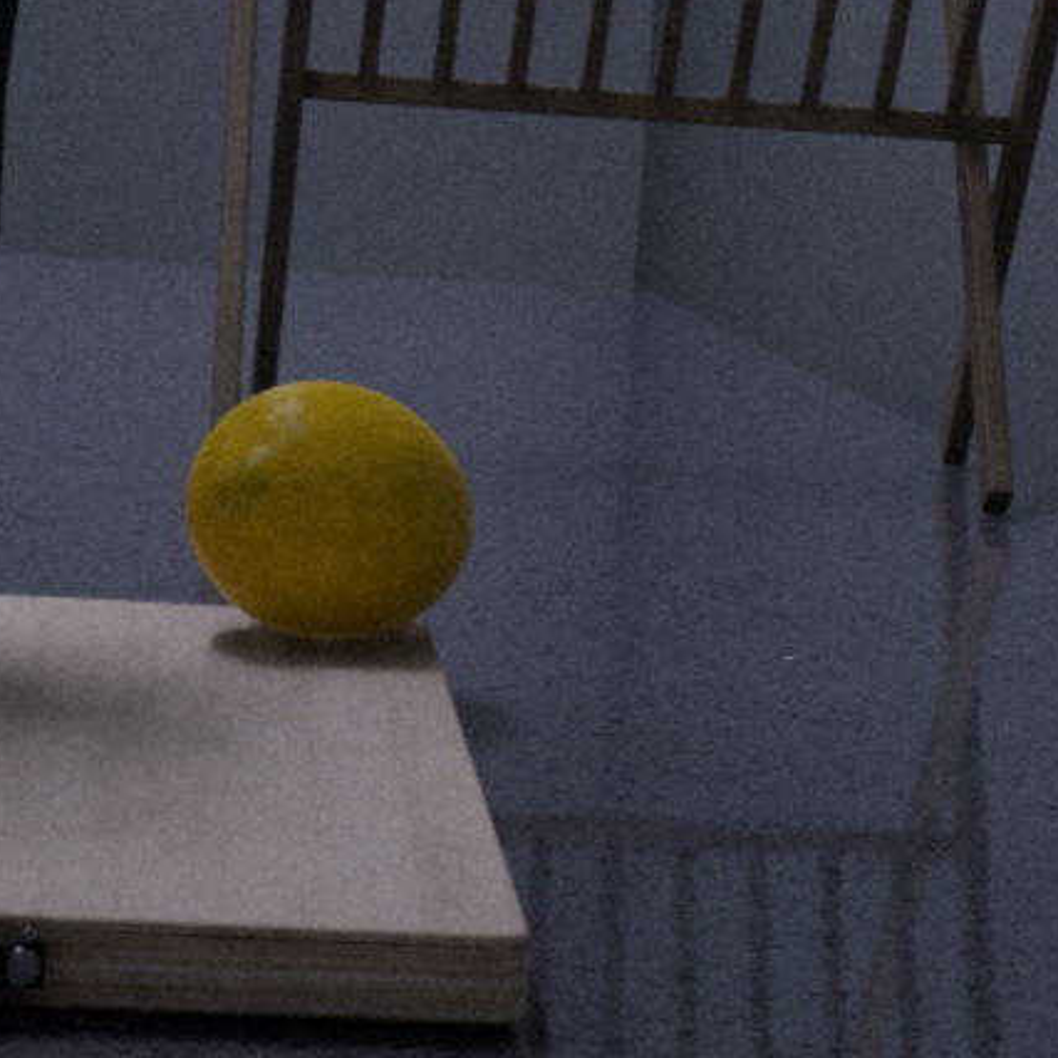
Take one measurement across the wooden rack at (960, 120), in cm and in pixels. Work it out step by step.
Real span ≈ 33.0 cm
Edge pixels: (230, 49), (1037, 135)
Span in pixels = √((1037 − 230)² + (135 − 49)²) = 812 px
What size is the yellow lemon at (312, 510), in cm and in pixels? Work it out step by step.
Real span ≈ 7.6 cm
Edge pixels: (186, 510), (473, 510)
Span in pixels = 473 − 186 = 287 px
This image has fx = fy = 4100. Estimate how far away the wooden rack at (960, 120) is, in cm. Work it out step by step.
Depth = focal length × real span ÷ span in pixels = 4100 × 33.0 ÷ 812 = 166.6 cm
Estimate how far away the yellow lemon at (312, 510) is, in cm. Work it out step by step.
Depth = focal length × real span ÷ span in pixels = 4100 × 7.6 ÷ 287 = 108.6 cm
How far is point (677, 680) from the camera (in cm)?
114.8
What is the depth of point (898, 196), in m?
2.746
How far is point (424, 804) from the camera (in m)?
0.848
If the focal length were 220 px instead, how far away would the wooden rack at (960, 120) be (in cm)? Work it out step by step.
Depth = focal length × real span ÷ span in pixels = 220 × 33.0 ÷ 812 = 8.9 cm
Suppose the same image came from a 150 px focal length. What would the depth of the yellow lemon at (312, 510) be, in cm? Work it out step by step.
Depth = focal length × real span ÷ span in pixels = 150 × 7.6 ÷ 287 = 4.0 cm
